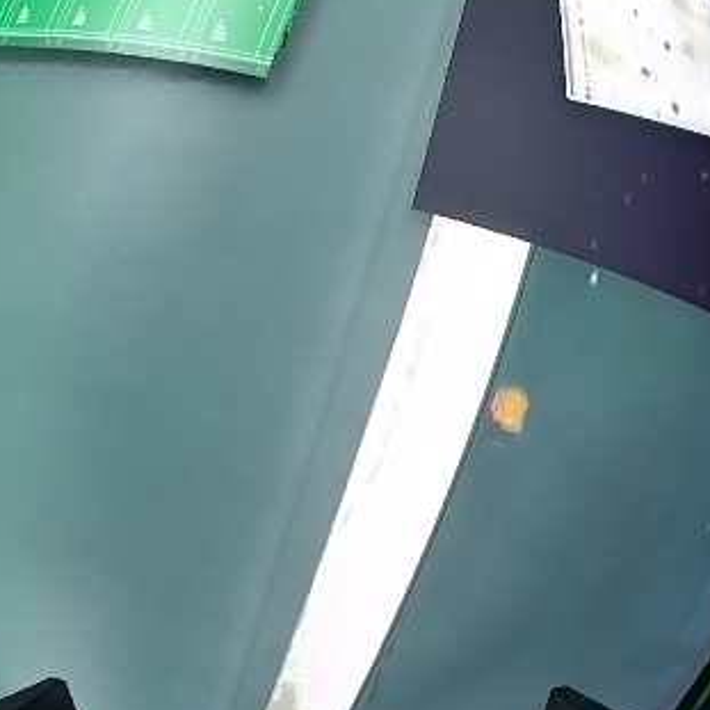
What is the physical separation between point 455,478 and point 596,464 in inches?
2.96

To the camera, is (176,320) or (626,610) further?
(626,610)

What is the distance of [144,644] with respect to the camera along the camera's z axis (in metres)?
0.24

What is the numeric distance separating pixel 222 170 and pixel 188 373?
9.5 centimetres

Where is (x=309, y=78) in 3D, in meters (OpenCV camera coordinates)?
(-0.020, -0.128, 0.213)

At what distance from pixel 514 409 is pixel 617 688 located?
0.723 feet

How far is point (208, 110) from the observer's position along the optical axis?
0.698 ft

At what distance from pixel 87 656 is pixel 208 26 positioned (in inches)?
13.97

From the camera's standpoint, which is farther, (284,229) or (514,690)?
(514,690)

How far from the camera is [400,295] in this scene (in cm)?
22.7

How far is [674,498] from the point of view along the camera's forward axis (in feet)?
0.79

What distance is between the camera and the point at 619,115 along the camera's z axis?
21.3 centimetres

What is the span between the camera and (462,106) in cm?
21.0

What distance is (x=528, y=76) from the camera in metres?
0.21

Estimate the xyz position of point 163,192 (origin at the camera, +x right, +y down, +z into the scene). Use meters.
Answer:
(-0.088, -0.076, 0.217)

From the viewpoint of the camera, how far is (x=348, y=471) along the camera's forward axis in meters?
0.24

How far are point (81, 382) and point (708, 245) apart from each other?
330 millimetres

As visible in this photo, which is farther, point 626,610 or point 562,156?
point 626,610

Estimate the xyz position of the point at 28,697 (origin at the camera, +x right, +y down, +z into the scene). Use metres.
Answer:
(-0.053, 0.056, 0.058)

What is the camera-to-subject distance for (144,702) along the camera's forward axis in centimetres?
25.1

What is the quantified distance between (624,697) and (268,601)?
0.25 m
